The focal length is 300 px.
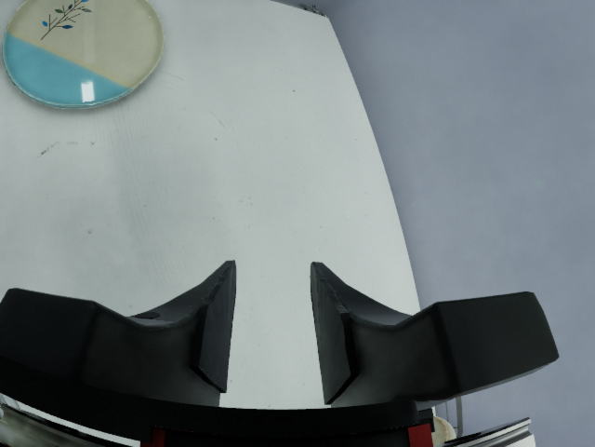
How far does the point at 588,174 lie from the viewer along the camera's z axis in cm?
33.5

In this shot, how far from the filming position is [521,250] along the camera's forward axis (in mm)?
459

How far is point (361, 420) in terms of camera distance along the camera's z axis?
2.6 cm

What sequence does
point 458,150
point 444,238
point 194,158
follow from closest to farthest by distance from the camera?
point 194,158
point 458,150
point 444,238

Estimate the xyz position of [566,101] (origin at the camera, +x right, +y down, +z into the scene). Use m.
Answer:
(0.445, -0.200, 0.332)

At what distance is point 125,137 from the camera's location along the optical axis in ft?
0.950

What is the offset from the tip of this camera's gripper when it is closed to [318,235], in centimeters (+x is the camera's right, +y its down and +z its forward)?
(4.3, 0.1, 31.8)

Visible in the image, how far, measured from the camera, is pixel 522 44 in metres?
0.353

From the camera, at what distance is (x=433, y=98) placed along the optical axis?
19.98 inches

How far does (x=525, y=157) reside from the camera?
1.363 ft

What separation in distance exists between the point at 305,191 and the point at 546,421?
79.4 centimetres

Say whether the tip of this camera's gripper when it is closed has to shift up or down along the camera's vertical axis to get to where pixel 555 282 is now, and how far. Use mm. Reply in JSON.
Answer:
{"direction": "down", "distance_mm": 94}

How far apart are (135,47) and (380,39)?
1.577 feet

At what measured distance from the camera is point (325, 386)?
107 millimetres

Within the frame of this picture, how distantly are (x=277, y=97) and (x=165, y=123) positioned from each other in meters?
0.194

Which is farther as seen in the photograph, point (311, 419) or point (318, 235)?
point (318, 235)

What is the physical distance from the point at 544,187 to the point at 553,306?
0.769ft

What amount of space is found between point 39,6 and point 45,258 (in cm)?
30.4

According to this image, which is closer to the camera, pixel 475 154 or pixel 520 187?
pixel 520 187

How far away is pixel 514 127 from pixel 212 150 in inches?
19.39

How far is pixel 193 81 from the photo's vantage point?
35.4cm

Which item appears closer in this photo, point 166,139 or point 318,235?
point 166,139

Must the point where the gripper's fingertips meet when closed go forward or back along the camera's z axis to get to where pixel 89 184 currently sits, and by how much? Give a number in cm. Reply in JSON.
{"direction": "forward", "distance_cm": 11.6}

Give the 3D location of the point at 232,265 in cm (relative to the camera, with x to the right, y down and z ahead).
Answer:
(-3.0, 2.0, 13.9)

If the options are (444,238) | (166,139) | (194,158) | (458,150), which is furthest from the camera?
(444,238)

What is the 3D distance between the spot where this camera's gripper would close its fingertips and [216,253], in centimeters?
22.1

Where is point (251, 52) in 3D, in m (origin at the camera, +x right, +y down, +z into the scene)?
(-0.073, -0.272, 0.427)
